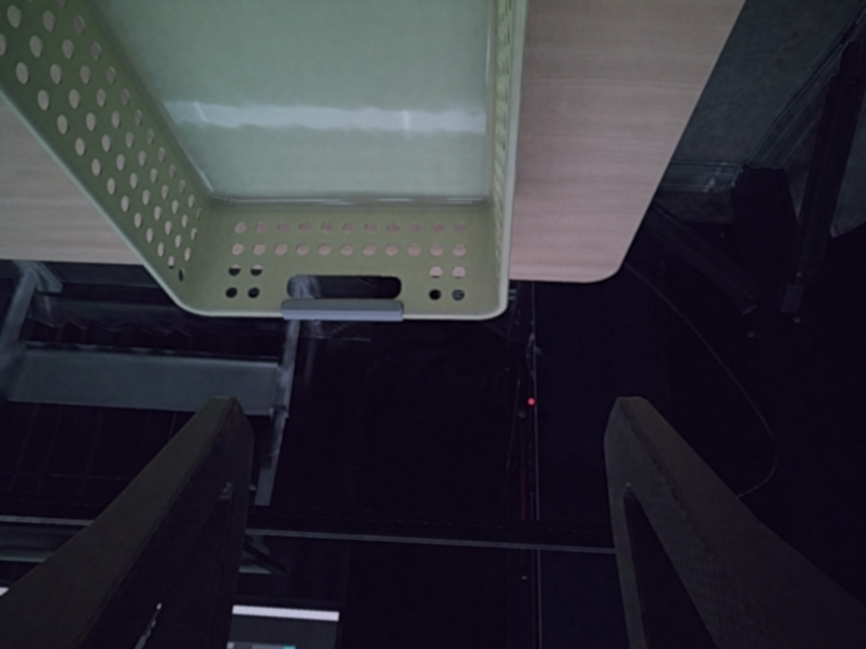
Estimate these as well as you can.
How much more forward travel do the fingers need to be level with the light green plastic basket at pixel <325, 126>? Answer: About 286 mm.
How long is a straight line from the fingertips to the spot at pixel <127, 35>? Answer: About 311 mm.
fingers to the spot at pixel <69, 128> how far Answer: About 272 mm.
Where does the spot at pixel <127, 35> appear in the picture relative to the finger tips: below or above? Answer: Above.
